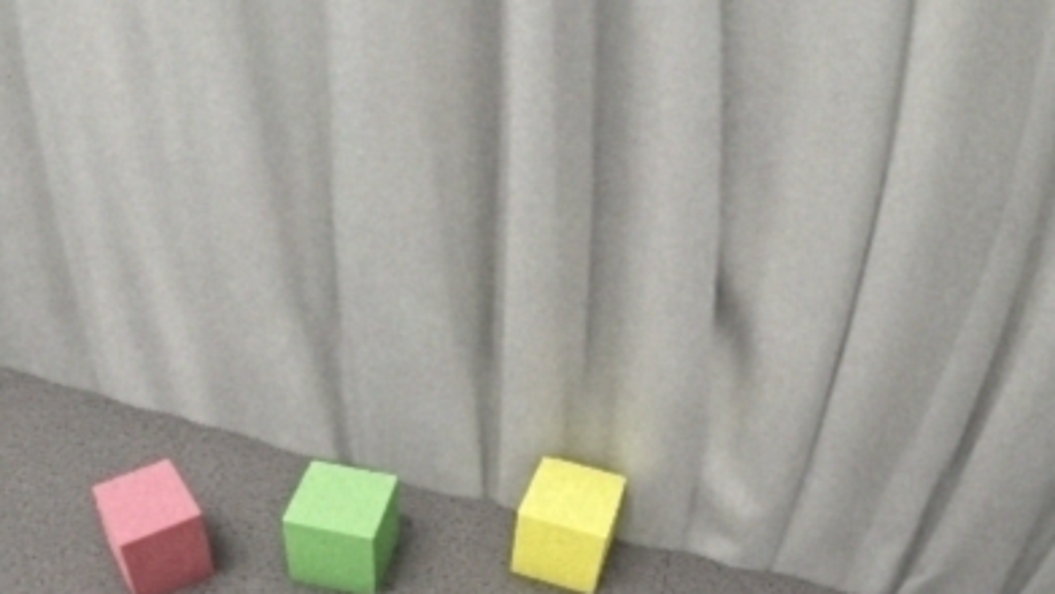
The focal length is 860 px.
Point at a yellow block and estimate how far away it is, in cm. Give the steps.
Pixel: (554, 508)
Edges: (548, 582), (582, 467)
Size in pixels = sqrt((582 - 548)^2 + (582 - 467)^2) = 120 px
Actual size ≈ 7.3 cm
Distance = focal length * actual size / size in pixels = 860 * 7.3 / 120 = 52.3 cm
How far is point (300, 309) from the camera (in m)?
0.525
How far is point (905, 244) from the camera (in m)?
0.366
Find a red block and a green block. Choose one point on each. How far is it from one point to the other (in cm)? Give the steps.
Red block: pixel (157, 500), depth ≈ 48.3 cm
Green block: pixel (362, 517), depth ≈ 48.1 cm
Difference across the image ≈ 12.1 cm
Depth difference = 48.3 - 48.1 = 0.2 cm
Total distance = sqrt(difference across the image^2 + depth difference^2) = sqrt(12.1^2 + 0.2^2) = 12.1 cm
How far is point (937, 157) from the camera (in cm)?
33.5
